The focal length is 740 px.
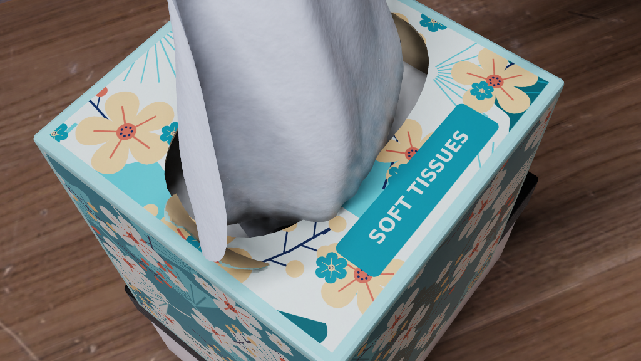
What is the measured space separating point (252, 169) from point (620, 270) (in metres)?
0.304

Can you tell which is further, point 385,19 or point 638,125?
point 638,125

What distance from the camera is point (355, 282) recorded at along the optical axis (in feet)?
0.609

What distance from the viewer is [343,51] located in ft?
0.553

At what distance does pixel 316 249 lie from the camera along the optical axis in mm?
191

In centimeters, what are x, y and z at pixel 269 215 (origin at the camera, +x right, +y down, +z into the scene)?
(-1.4, 0.9, 19.8)

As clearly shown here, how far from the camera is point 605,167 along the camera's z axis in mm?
450

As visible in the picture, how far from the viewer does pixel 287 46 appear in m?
0.152

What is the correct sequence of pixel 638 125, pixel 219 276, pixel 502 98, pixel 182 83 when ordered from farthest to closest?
pixel 638 125
pixel 502 98
pixel 219 276
pixel 182 83

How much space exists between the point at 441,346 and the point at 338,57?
26.6cm

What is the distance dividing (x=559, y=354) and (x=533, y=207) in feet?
0.292

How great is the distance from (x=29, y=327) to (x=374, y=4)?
303 millimetres

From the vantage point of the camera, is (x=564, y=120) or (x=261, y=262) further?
(x=564, y=120)

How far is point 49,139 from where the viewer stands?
0.210m

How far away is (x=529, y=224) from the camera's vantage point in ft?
1.416

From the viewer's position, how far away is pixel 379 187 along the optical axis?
20.0 cm

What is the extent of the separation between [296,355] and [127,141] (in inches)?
3.05

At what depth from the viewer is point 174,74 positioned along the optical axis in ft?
0.727

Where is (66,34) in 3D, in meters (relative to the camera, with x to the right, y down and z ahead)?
(-0.179, -0.102, 0.517)

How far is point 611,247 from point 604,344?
0.059 metres

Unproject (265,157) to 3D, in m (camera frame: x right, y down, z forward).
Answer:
(-0.013, -0.005, 0.176)

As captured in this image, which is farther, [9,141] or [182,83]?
[9,141]

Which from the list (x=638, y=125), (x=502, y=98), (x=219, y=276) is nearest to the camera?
(x=219, y=276)
